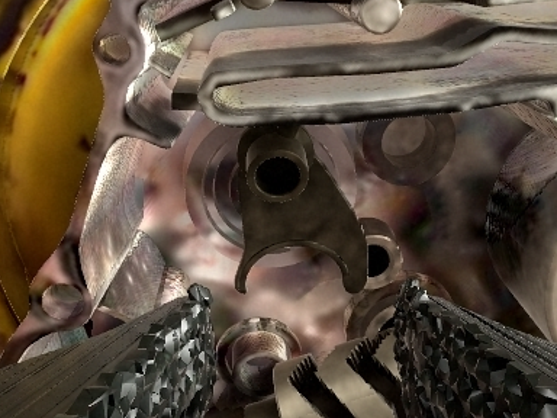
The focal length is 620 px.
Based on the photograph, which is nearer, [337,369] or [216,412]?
[337,369]

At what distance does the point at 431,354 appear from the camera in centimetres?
9.0

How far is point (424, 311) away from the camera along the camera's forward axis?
0.303 ft

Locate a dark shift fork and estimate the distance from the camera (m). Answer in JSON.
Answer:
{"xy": [299, 212], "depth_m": 0.172}

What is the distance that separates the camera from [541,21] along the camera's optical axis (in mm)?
131

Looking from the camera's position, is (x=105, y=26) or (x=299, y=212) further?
(x=299, y=212)

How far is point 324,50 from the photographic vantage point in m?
0.131

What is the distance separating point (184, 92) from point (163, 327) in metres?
0.065

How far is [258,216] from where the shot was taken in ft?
0.566

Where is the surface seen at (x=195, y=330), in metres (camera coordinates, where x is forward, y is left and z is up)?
(0.091, 0.012, -0.017)

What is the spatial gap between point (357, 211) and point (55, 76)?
10.8cm

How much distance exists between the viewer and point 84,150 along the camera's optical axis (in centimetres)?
21.7

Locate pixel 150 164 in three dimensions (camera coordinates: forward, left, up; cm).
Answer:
(18.2, 3.7, 1.3)

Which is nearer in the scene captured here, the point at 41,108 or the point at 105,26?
the point at 105,26

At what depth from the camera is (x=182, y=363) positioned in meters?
0.083

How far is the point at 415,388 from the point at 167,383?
43mm

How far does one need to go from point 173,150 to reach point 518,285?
0.108m

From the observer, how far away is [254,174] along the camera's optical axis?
0.155 metres
